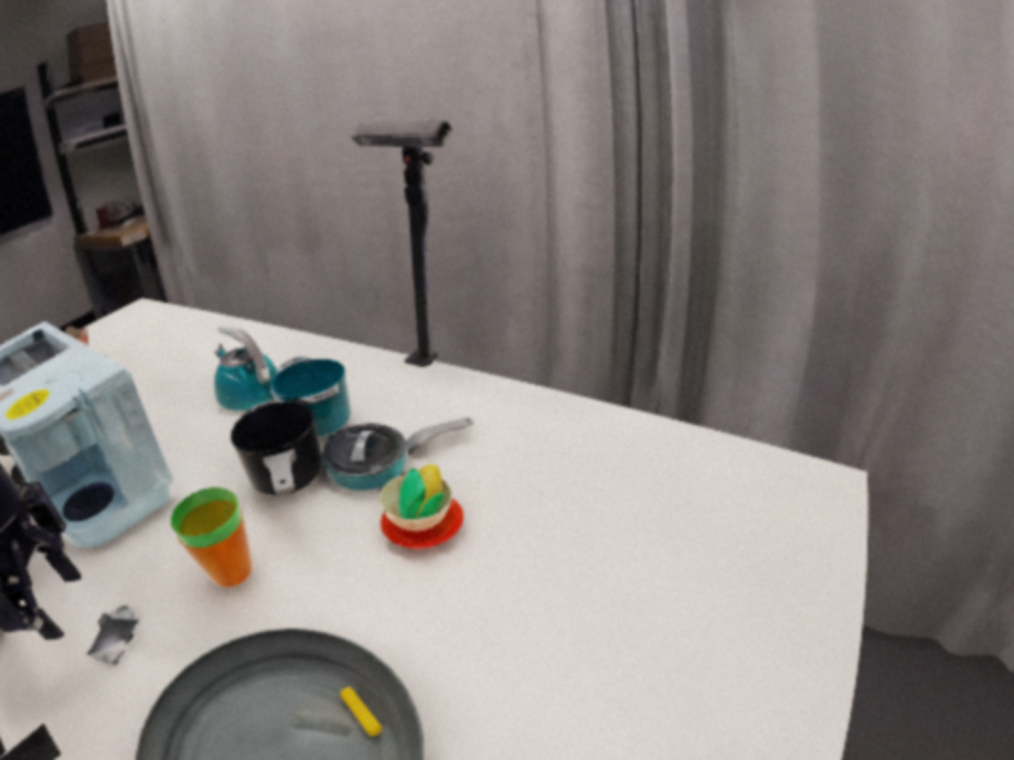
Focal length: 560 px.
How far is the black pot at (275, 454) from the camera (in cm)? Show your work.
Actual size ≈ 10.4 cm
Edges: (239, 458), (317, 438)
Apparent size = sqrt((317 - 239)^2 + (458 - 438)^2) = 81 px
Depth = focal length * actual size / apparent size = 560 * 10.4 / 81 = 71.9 cm
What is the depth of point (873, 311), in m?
0.86
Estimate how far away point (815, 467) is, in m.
0.62
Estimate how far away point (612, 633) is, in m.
0.48
